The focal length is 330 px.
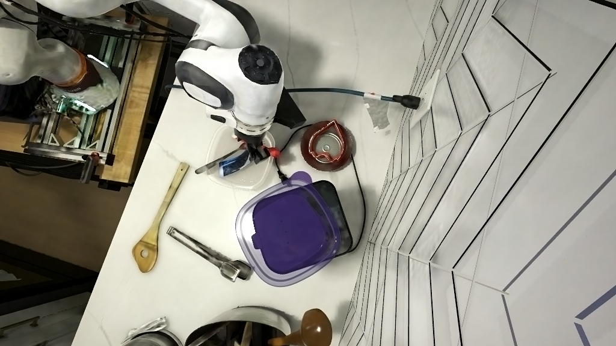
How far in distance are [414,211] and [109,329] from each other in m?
0.819

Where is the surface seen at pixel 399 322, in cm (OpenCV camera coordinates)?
(10.9, 17.9, 39.3)

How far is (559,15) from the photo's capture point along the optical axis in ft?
0.782

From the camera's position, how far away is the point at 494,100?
310mm

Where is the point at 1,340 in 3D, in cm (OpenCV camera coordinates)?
(-98.2, 53.8, 105.5)

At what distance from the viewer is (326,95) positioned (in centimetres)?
90.1

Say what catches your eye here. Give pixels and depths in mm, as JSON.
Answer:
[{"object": "purple lunch box lid", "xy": [289, 240], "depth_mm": 589}, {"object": "heart shaped cookie cutter", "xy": [342, 151], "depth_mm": 821}, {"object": "snack bar", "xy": [239, 165], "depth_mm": 860}, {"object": "wooden utensil", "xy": [148, 264], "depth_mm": 843}]

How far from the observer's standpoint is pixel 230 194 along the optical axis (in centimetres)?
87.0

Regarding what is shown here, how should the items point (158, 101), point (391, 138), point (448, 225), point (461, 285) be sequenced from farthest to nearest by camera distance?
point (158, 101) → point (391, 138) → point (448, 225) → point (461, 285)

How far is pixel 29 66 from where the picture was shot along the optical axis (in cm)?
77.3

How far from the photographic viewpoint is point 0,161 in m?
1.103

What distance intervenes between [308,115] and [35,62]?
26.41 inches

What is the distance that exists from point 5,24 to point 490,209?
1.006 m

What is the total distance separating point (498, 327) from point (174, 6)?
62.8 cm

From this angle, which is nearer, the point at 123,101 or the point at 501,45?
the point at 501,45

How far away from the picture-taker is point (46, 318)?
4.159 ft

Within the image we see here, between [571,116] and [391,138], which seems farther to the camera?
[391,138]

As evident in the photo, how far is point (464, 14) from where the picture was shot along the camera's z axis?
1.743ft
